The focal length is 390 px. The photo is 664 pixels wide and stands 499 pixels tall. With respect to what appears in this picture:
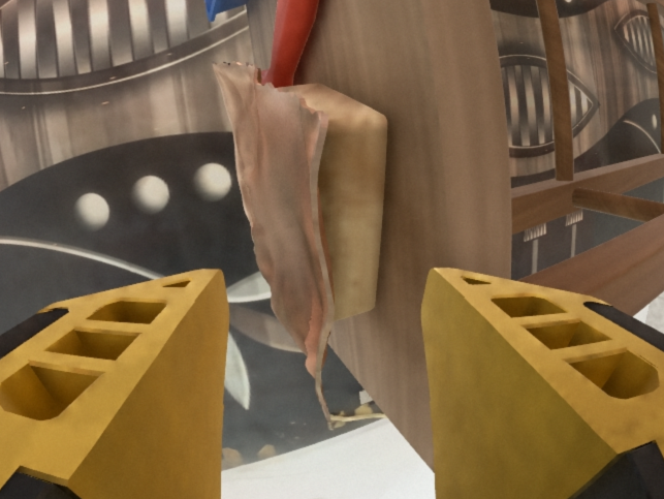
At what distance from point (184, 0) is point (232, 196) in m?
0.218

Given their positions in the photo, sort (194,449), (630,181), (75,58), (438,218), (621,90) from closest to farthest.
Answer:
(194,449), (438,218), (75,58), (630,181), (621,90)

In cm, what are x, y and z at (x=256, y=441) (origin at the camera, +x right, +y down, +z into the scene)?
(-10.0, 26.5, 48.6)

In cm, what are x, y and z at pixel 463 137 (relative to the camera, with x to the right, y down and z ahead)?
(3.8, -3.1, 10.4)

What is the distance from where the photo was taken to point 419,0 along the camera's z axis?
9.0cm

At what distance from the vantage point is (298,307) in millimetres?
159

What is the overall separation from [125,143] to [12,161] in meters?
0.129

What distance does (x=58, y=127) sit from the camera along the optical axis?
30.9cm

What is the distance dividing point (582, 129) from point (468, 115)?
657mm

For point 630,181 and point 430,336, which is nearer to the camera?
point 430,336

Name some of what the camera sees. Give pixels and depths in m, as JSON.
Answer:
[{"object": "cloth", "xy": [277, 190], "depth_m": 0.133}]

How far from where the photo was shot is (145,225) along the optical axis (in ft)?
1.211

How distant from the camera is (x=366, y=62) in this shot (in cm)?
12.6

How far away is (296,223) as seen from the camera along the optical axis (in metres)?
0.131

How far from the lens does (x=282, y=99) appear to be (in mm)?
105

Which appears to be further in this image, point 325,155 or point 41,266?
point 41,266

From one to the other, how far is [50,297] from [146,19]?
12.33 inches

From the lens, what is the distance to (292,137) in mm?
106
